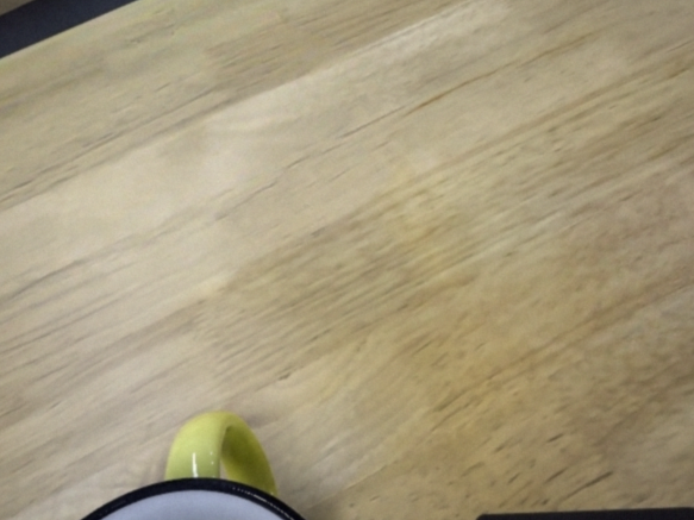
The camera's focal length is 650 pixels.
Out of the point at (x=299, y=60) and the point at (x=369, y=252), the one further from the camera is the point at (x=299, y=60).
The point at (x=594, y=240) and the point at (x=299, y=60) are 18cm apart.
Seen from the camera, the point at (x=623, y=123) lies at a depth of 30cm.
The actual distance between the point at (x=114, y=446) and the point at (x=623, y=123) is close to 26cm.
